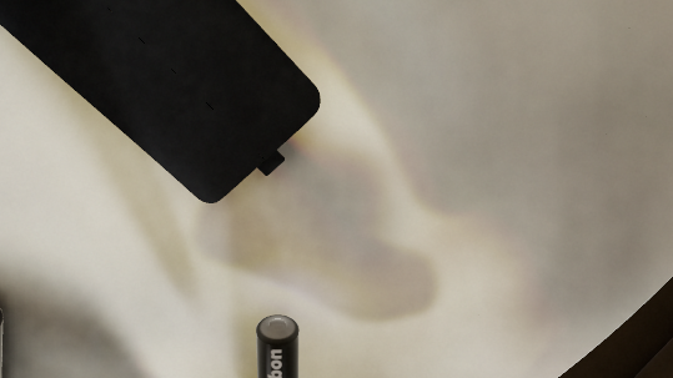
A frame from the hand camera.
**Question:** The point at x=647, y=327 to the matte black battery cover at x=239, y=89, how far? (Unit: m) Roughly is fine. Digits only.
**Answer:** 0.69

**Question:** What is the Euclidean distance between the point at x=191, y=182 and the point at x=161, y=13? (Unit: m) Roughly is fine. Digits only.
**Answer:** 0.03

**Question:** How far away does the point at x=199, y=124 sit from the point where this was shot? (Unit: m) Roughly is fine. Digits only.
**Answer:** 0.10

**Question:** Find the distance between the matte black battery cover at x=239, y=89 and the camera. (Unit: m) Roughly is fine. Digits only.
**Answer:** 0.10

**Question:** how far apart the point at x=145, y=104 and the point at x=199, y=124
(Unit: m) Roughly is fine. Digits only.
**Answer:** 0.01

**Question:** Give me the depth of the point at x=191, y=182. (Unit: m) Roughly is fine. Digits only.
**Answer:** 0.10

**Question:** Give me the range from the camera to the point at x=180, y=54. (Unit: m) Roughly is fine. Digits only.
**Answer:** 0.09

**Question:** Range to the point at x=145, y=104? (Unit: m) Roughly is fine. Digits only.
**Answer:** 0.09

